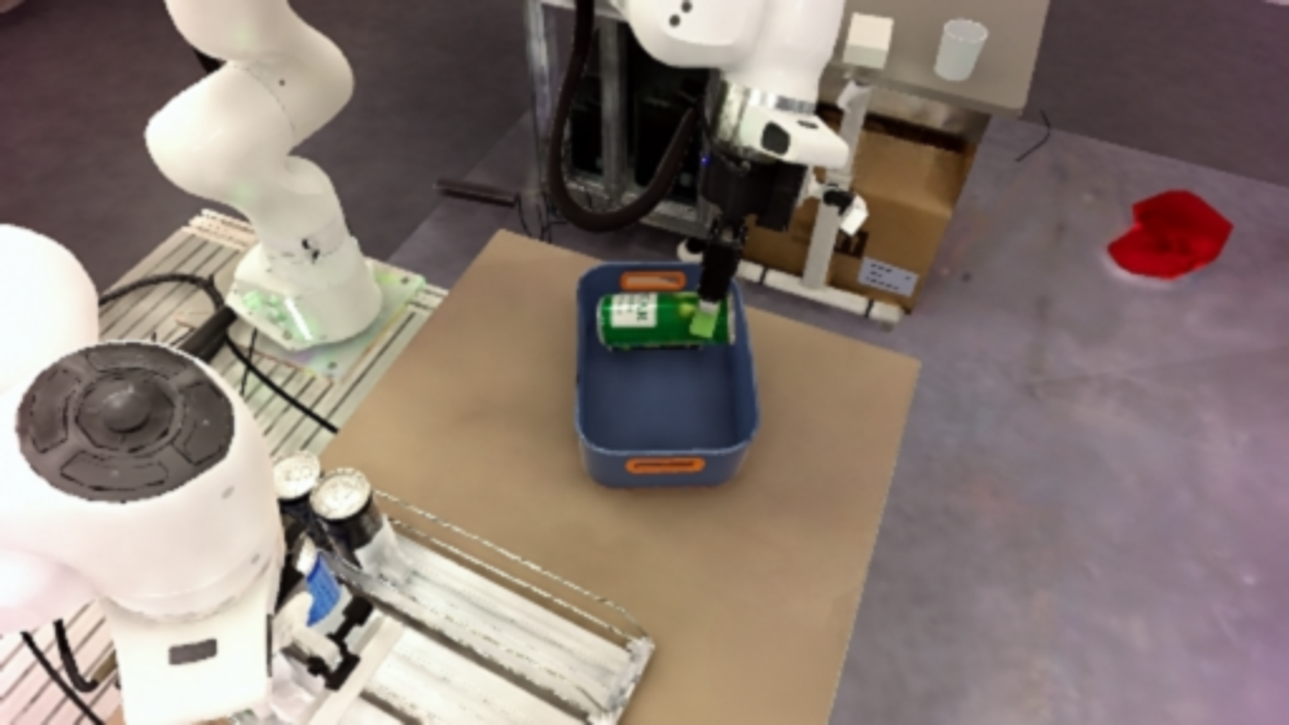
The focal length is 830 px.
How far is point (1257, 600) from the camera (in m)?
1.815
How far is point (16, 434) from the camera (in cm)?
30.1
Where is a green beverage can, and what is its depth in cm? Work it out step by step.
Location: (625, 323)
Edges: (597, 320), (734, 317)
Span in pixels = √((734 - 597)² + (320 - 317)²) = 137 px
True span ≈ 13.3 cm
Depth = focal length · true span / span in pixels = 830 · 13.3 / 137 = 80.6 cm
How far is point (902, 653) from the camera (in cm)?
171.6
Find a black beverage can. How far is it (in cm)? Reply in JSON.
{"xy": [336, 507], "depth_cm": 74.8}
